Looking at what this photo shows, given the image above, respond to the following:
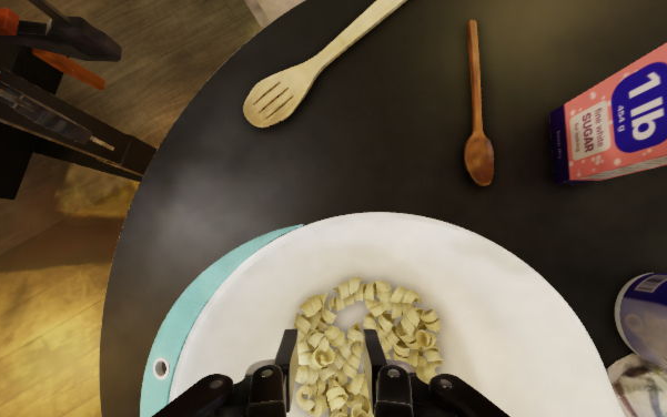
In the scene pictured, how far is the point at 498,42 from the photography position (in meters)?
0.39

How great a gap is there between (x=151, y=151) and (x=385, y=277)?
0.66 metres

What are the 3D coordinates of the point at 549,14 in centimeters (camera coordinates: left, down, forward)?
(-29.5, -26.4, 39.4)

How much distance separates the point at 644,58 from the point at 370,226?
30.2cm

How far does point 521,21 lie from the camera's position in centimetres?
39.3

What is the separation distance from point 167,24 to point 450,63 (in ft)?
4.43

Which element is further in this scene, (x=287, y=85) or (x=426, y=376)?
(x=287, y=85)

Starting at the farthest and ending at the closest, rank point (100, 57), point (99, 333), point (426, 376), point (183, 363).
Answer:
point (99, 333) > point (100, 57) > point (426, 376) > point (183, 363)

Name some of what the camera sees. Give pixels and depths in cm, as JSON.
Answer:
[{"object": "brown wooden spoon", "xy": [479, 149], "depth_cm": 36.6}, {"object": "slotted wooden utensil", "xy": [297, 85], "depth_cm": 37.0}]

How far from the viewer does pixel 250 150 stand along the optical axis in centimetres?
36.9

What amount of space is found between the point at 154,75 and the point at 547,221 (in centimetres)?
144.1

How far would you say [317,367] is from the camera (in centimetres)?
30.1

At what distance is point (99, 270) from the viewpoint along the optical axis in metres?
1.09

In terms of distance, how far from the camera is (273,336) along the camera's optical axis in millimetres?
290

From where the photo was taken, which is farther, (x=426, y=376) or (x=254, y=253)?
(x=426, y=376)

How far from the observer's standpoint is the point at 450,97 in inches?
14.92

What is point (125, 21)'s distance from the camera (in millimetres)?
1222

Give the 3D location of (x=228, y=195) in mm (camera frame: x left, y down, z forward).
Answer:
(136, -16, 361)
